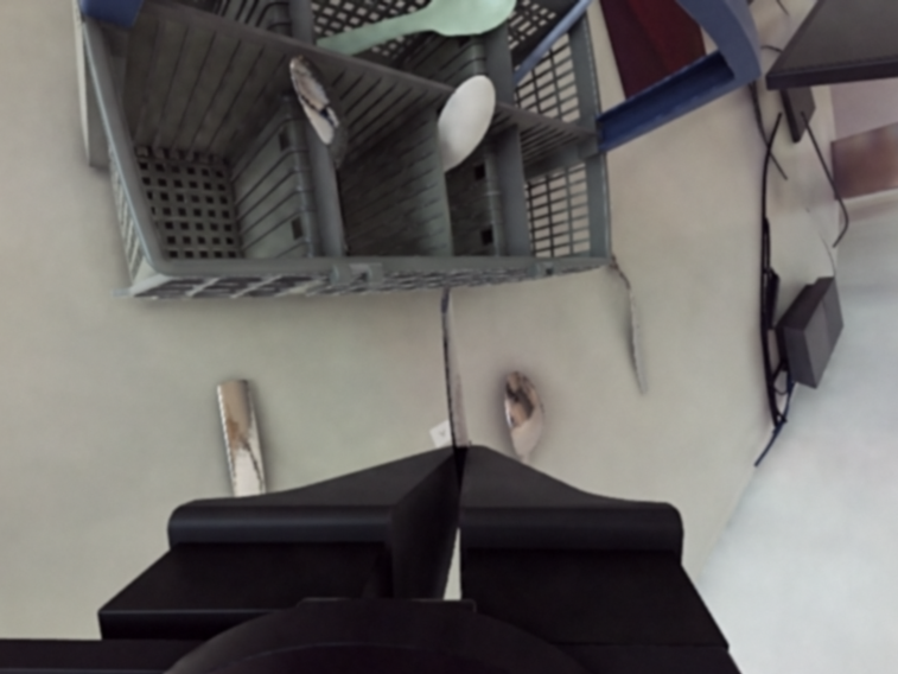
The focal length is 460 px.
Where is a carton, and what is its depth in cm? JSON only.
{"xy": [866, 154], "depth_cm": 109.4}
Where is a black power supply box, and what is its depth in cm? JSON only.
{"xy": [815, 312], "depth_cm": 82.3}
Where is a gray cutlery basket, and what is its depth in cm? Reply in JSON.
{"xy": [209, 61], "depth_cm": 15.0}
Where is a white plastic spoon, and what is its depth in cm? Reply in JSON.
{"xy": [476, 100], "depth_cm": 19.7}
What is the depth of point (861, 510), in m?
0.600
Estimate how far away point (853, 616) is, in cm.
48.6
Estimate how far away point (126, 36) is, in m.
0.122
